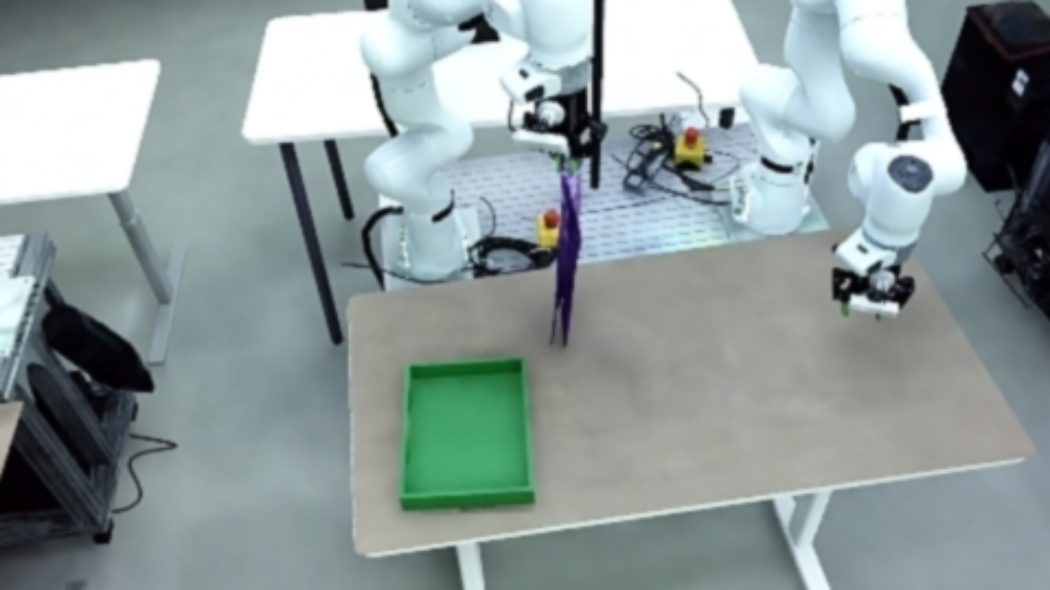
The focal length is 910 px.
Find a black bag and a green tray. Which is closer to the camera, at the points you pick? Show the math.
Black bag: at (130, 371), depth ≈ 237.3 cm
Green tray: at (457, 439), depth ≈ 168.4 cm
Depths: 168.4 < 237.3
Closer to the camera: green tray
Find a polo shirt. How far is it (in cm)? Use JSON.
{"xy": [568, 202], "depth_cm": 152.3}
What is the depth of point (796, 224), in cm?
218.4
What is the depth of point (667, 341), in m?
1.820
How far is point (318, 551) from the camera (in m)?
2.486
